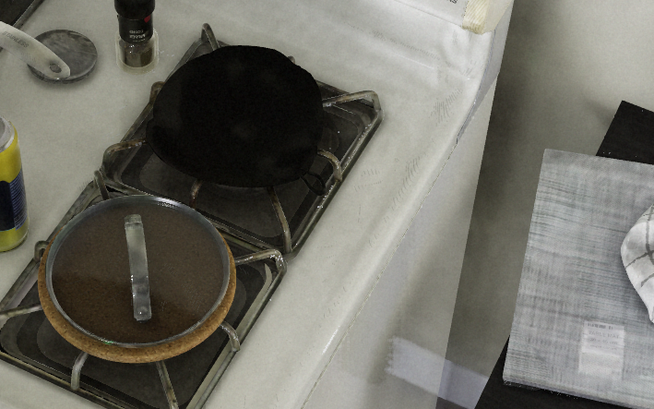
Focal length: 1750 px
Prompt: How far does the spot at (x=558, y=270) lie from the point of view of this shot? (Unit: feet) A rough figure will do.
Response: about 6 ft

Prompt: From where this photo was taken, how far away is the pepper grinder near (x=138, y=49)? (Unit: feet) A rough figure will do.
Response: about 6 ft

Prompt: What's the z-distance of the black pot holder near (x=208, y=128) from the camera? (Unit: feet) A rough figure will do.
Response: about 6 ft

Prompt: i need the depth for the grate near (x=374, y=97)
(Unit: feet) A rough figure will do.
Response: about 6 ft

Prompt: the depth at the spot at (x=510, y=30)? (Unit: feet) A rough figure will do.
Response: about 7 ft

